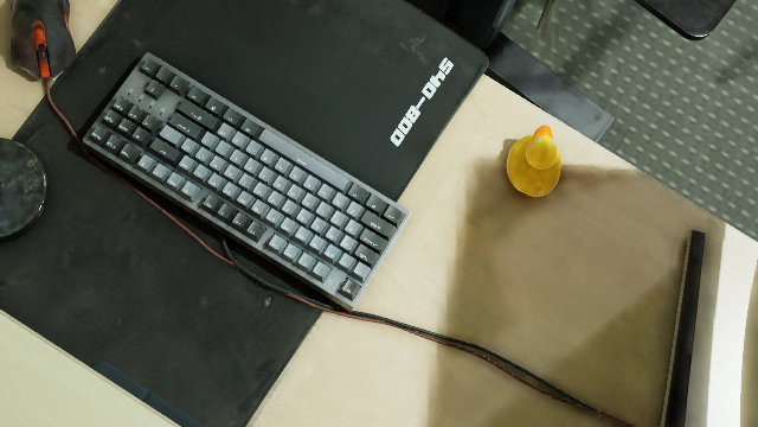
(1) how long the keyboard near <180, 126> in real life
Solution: 0.35 meters.
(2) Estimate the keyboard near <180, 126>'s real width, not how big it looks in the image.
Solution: 0.14 meters, roughly.
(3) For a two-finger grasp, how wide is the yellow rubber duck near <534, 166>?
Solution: I'd say 0.07 meters.
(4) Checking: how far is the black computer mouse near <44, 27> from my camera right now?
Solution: Estimated at 1.59 meters.
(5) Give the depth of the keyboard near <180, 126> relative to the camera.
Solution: I'd estimate 1.58 meters.
